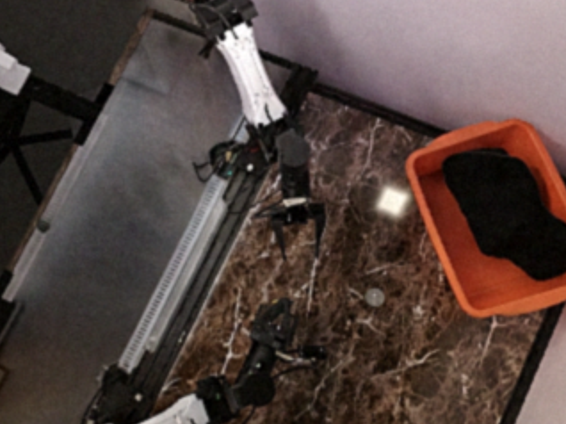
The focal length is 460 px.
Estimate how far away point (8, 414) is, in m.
1.153
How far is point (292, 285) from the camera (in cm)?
110.3
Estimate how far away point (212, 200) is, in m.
1.164
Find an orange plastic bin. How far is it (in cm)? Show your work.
Pixel: (488, 277)
Edge pixels: (462, 128), (539, 309)
Size in pixels = sqrt((539 - 462)**2 + (309 - 128)**2) = 197 px
Actual size ~ 40.7 cm
Depth = focal length * actual size / size in pixels = 460 * 40.7 / 197 = 95.0 cm
